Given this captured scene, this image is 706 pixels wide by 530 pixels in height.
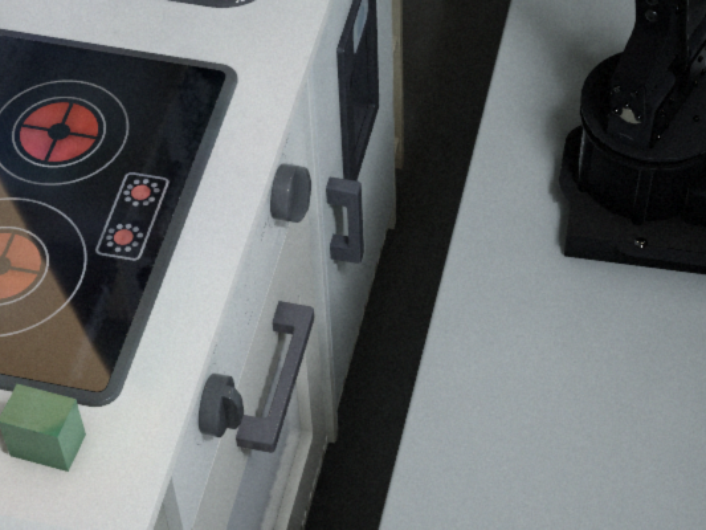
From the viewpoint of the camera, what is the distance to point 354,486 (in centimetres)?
162.7

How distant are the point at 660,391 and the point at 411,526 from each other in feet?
0.632

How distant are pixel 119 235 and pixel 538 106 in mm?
369

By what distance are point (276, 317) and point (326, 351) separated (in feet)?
0.737

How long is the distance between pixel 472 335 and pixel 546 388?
6.4 cm

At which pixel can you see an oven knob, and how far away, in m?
[293, 206], 1.204 m

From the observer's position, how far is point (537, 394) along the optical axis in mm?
1165

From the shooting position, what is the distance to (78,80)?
3.879 ft

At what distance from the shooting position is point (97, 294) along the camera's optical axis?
1.075 meters

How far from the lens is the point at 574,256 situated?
4.036 feet

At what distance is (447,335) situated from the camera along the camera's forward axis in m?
1.195

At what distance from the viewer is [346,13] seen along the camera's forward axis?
4.427 ft

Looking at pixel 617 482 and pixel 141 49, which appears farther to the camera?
pixel 141 49

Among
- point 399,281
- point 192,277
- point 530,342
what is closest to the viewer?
point 192,277

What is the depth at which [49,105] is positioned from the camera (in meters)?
1.169

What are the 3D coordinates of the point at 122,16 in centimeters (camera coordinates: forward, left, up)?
(122.2, 15.9, 17.2)

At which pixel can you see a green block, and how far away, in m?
(44, 427), 0.979 m

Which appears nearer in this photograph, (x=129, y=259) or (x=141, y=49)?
(x=129, y=259)

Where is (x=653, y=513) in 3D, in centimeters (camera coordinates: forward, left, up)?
(110.9, -18.9, -15.6)
